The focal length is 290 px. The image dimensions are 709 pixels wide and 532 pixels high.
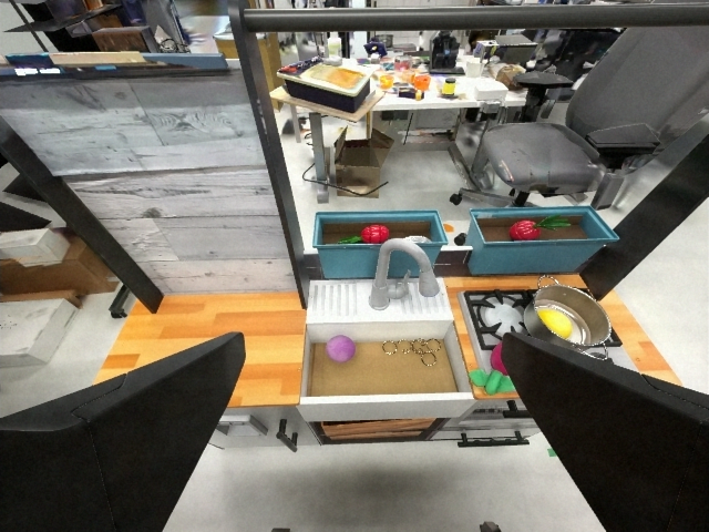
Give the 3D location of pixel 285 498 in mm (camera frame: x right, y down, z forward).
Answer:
(-213, 715, 890)

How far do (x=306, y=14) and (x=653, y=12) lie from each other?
1.191 feet

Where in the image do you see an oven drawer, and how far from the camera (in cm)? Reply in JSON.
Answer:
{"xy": [510, 432], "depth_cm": 87.5}

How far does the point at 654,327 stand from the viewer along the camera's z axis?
4.100ft

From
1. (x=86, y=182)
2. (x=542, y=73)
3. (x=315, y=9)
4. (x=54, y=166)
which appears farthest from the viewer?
(x=542, y=73)

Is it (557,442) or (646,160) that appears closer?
(557,442)

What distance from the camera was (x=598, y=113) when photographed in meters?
1.22

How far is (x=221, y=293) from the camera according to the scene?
26.79 inches

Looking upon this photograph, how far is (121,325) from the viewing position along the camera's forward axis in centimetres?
128.1

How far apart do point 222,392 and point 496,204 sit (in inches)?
70.73

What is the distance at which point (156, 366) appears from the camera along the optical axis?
0.07m

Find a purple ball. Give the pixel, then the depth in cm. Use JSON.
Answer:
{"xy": [338, 345], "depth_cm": 64.5}

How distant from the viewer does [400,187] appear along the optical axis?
6.311 ft

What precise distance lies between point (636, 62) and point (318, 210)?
1.51 metres

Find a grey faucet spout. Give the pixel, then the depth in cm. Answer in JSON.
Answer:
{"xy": [429, 286], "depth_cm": 50.6}

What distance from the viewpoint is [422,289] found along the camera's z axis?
1.696ft

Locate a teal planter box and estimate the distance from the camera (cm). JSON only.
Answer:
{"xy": [501, 252], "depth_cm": 58.6}

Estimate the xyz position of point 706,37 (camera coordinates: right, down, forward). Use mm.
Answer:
(1103, -718, 906)

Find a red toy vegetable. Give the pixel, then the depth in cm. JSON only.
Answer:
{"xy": [373, 232], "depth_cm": 58.9}

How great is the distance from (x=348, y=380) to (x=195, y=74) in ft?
1.95

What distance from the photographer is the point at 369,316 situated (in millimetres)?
642

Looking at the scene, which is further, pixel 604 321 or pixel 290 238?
pixel 604 321
